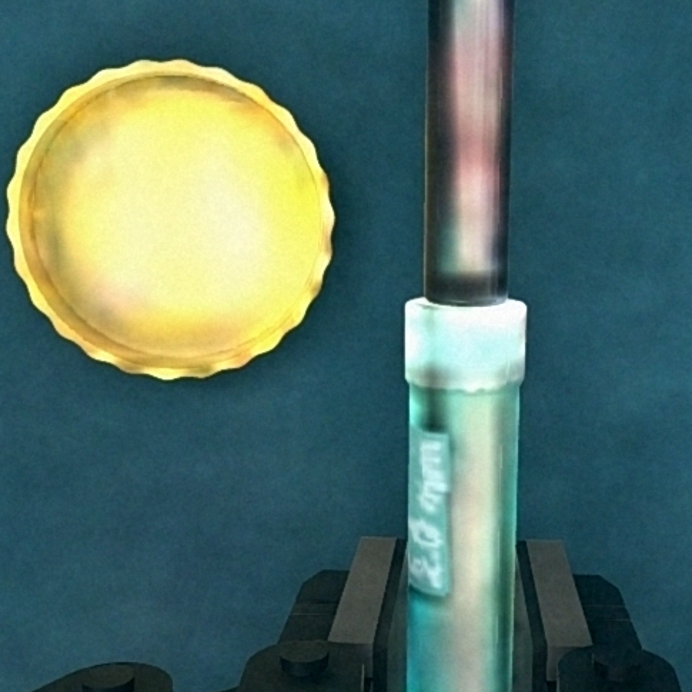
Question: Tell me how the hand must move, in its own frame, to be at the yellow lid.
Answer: Left 47 millimeters / up 58 millimeters / forward 31 millimeters.

